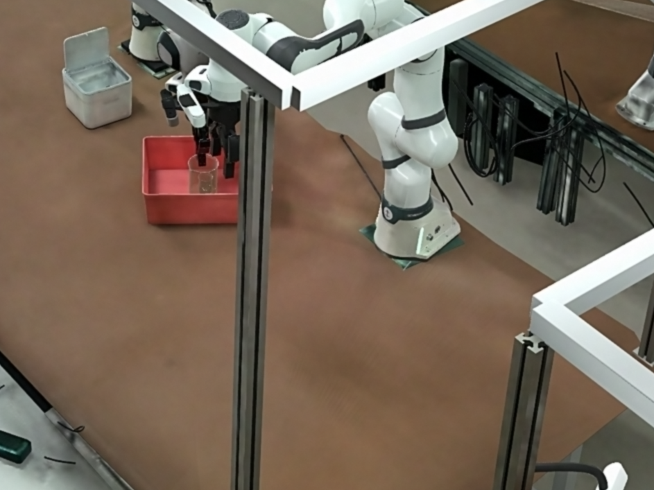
- Checking: how far is point (x=490, y=378) from my camera right now? I need it in feet. Tell me briefly.
- 13.1 ft.
- From this vantage point, how far off is the white bin seen at (x=90, y=60)? I need it in feet. Answer in a sentence.
- The white bin seen at (x=90, y=60) sits about 15.3 ft away.
- How far away from the viewer does point (x=97, y=195) sit? I need it in feet. Tell me briefly.
- About 14.5 ft.
- In three-dimensional space, how far apart are point (x=313, y=448) and the white bin seen at (x=90, y=60)? I need it in feet. Tell me briefly.
- Estimated: 4.7 ft.
- What's the depth of point (x=251, y=357) in this frame? I need it in feet. Tell me briefly.
- Close to 10.1 ft.
- Who's closer to the camera, point (x=123, y=71) or point (x=313, y=448)? Tell me briefly.
- Looks like point (x=313, y=448).
- Let me check the distance from point (x=97, y=195) to point (x=503, y=344). I need it in feet. Tell me briefly.
- Around 3.7 ft, point to point.
